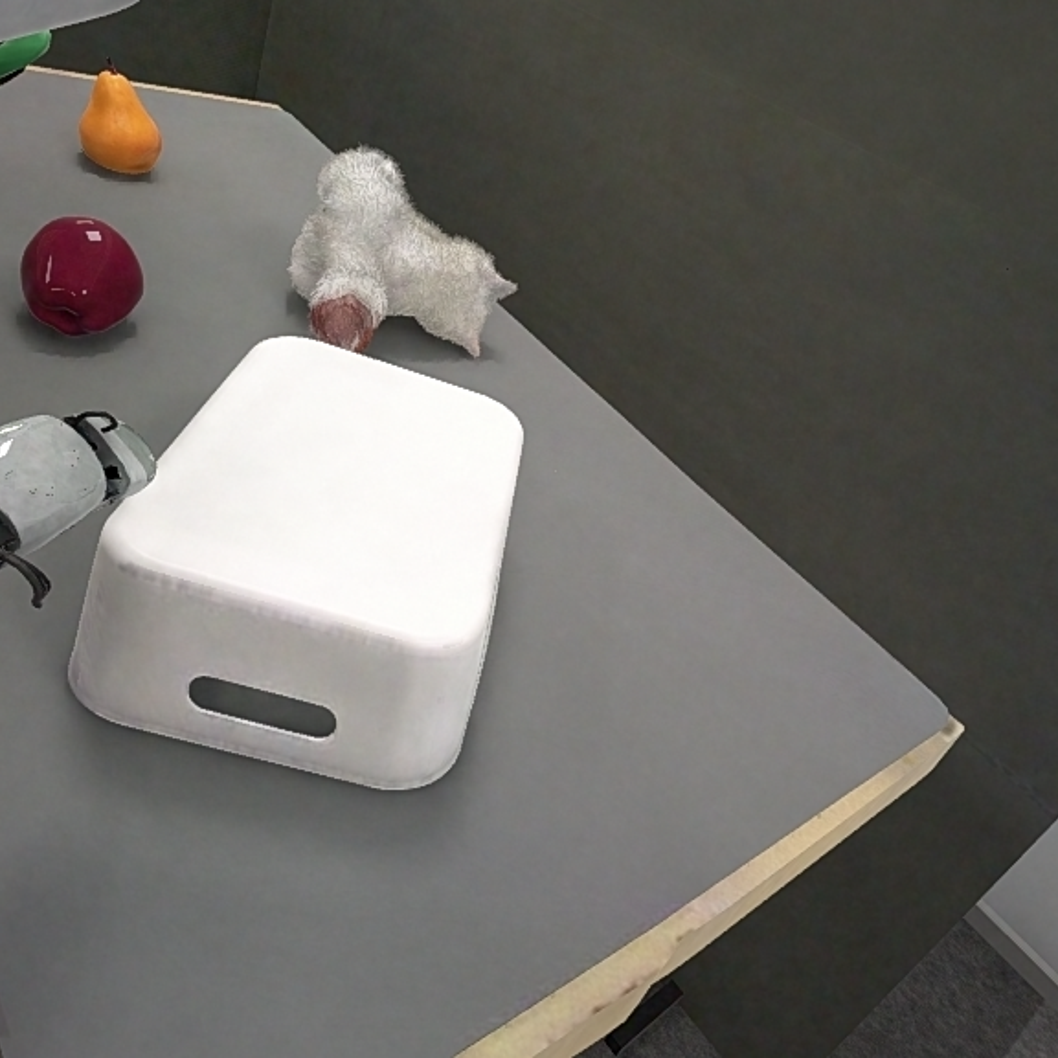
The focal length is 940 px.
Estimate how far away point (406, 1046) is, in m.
0.387
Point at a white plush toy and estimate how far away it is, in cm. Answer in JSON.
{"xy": [379, 230], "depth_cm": 80.0}
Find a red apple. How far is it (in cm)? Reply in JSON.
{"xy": [83, 300], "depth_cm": 66.6}
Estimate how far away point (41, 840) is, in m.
0.401
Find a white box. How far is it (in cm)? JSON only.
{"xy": [315, 452], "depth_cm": 52.6}
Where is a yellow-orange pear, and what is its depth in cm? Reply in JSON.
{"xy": [129, 149], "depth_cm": 92.2}
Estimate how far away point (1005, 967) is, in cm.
157.4
